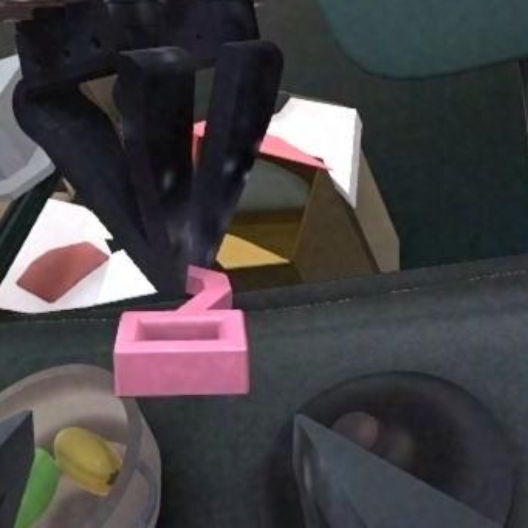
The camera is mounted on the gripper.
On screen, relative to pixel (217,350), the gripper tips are lower.
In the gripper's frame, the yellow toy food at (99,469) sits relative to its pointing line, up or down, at 16 cm down.
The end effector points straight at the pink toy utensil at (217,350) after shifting 1 cm to the right and 1 cm up.
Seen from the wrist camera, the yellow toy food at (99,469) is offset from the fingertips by 4 cm to the left.
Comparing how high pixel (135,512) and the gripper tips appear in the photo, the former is lower.
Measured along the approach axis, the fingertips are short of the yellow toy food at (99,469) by 24 cm.
